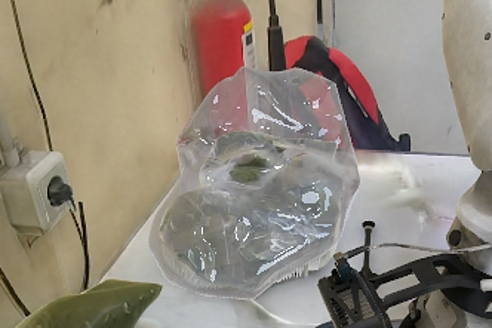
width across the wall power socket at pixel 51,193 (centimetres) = 9
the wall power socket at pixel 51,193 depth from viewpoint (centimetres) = 78
